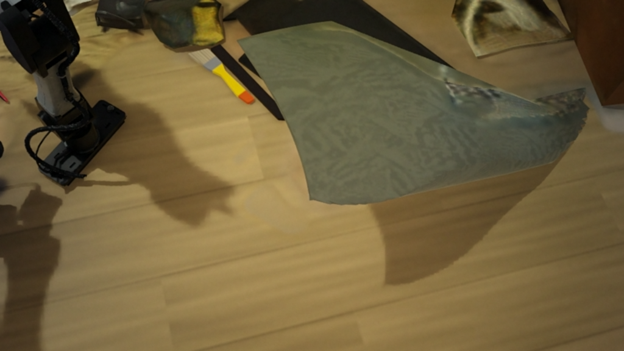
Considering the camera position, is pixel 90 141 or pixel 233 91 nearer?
pixel 90 141

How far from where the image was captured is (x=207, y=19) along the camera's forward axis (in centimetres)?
149.0

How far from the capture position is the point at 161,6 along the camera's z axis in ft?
4.822

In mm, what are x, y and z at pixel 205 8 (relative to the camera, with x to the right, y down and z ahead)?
(-244, -384, 1503)

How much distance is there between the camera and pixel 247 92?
4.699 feet

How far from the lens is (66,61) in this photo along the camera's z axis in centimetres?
100.9

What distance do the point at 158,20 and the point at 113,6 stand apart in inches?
4.67

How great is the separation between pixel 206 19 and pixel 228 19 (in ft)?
0.193

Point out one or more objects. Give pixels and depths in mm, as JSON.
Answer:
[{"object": "long black strip", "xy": [251, 86], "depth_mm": 1438}]

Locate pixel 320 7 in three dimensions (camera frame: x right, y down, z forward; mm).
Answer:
(19, -398, 1551)

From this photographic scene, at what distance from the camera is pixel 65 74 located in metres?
1.064

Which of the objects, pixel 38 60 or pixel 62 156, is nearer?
pixel 38 60

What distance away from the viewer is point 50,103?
116.4 cm

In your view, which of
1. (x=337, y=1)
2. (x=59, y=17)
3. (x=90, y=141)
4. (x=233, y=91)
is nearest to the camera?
(x=59, y=17)

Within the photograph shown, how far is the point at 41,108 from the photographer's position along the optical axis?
1.228m

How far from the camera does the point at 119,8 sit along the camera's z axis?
1.482 meters

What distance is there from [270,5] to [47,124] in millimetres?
595

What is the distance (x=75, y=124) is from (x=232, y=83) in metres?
0.377
